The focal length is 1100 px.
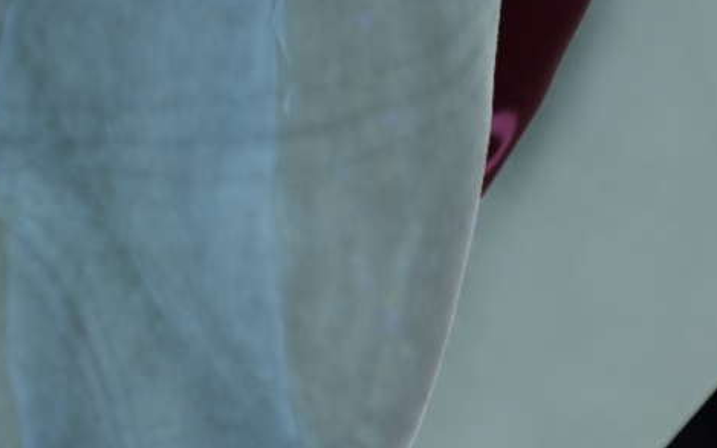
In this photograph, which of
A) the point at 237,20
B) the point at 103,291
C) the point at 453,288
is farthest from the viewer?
the point at 103,291

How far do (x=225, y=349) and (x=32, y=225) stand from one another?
49mm

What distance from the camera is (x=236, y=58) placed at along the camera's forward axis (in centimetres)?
11.9

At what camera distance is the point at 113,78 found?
141mm

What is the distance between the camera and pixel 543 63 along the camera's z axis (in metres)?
0.21

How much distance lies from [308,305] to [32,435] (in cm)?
6.5

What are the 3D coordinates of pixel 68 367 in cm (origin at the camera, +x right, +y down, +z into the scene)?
(-4.5, 2.2, 16.9)

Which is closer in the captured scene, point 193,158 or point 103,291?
point 193,158

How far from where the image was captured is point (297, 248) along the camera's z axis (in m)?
0.12

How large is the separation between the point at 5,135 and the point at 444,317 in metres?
0.07

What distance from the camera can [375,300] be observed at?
0.13 meters

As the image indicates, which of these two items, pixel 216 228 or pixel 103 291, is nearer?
pixel 216 228

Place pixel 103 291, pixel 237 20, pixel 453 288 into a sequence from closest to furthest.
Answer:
pixel 237 20 < pixel 453 288 < pixel 103 291

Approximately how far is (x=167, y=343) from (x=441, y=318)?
41 millimetres

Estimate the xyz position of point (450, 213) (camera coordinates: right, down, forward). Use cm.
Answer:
(1.1, -0.1, 13.3)

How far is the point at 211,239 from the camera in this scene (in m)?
0.13

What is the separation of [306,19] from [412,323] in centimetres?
4.0

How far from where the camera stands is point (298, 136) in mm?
120

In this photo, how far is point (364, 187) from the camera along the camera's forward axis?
0.405 ft

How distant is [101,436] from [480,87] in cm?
7.9

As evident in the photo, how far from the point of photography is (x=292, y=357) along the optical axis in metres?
0.13

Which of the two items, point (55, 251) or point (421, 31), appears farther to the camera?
point (55, 251)

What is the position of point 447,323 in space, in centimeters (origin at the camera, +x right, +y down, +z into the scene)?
(1.2, 1.3, 14.3)
